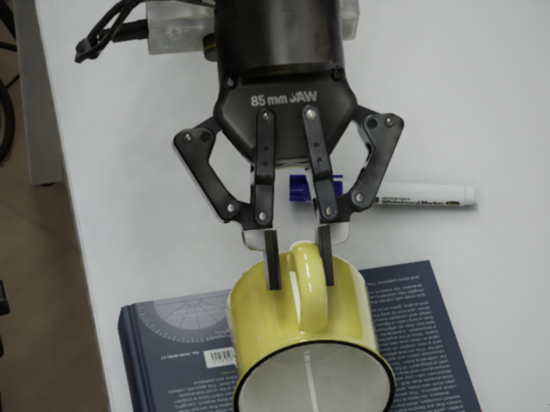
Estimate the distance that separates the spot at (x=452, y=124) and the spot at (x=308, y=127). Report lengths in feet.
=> 1.2 ft
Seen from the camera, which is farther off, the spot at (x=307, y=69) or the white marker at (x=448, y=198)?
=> the white marker at (x=448, y=198)
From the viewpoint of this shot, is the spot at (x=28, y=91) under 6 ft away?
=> no
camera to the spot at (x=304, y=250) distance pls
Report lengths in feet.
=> 4.0 ft
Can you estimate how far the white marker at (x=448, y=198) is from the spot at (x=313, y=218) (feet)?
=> 0.3 ft
